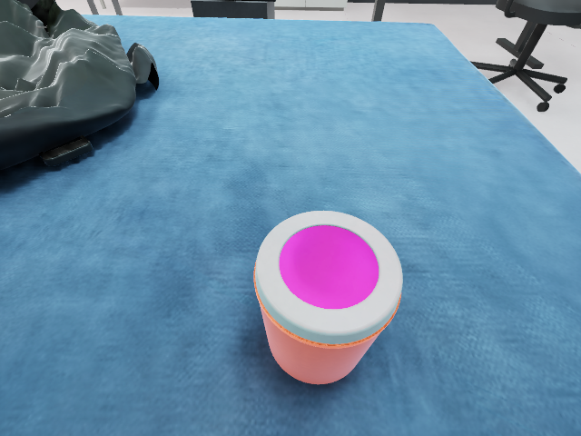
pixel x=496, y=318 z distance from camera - 13.3 centimetres.
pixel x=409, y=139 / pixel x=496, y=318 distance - 14.5 centimetres.
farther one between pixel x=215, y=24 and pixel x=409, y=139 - Pixel x=215, y=24.
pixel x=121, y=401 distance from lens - 10.9 centimetres.
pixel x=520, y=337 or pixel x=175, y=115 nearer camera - Pixel x=520, y=337.
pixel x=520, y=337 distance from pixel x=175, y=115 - 27.2 centimetres.
